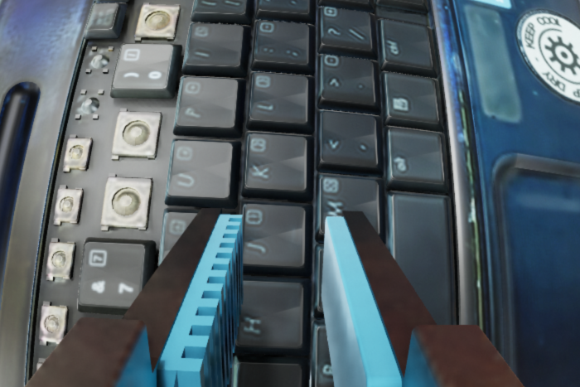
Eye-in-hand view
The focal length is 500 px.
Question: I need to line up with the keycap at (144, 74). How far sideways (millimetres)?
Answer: left by 37 mm

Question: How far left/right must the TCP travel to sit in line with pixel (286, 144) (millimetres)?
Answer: right by 1 mm

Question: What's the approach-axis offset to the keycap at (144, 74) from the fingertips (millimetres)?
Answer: 51 mm

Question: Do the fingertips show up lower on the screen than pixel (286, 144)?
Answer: yes

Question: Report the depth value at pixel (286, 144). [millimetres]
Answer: 123 mm

